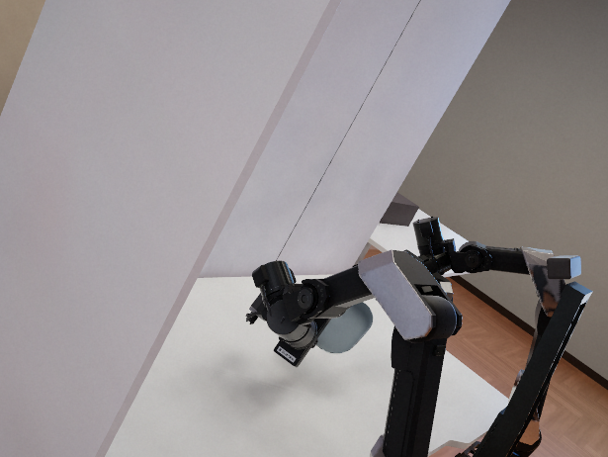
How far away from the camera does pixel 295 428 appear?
3.513 ft

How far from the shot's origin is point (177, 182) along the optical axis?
69.3 centimetres

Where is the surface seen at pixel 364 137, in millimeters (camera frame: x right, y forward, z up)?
(145, 1595, 220)

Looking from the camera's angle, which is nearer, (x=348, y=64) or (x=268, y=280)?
(x=268, y=280)

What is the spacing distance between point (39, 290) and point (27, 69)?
28.3 centimetres

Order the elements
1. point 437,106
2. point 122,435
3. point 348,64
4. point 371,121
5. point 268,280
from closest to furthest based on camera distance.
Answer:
1. point 122,435
2. point 268,280
3. point 348,64
4. point 371,121
5. point 437,106

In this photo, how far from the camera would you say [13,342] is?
0.836m

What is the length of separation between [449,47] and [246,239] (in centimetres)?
70.4

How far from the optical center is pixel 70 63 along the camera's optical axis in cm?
80.1

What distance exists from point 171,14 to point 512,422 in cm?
83.4

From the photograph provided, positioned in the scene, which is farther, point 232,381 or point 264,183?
point 264,183

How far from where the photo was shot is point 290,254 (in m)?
1.654

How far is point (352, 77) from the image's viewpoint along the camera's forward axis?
142.1cm

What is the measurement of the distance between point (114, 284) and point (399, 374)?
0.389 meters

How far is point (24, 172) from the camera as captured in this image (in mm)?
841

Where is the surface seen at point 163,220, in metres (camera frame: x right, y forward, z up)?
(-0.149, 0.701, 0.009)

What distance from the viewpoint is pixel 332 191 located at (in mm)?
1631

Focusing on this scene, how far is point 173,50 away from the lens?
2.315ft

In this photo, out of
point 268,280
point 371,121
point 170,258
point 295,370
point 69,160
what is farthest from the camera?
point 371,121

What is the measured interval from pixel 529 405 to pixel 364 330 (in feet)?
1.046

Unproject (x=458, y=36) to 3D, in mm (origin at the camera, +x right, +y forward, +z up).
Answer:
(383, 1649, 478)

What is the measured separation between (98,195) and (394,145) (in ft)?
3.589

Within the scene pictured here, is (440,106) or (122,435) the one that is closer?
(122,435)
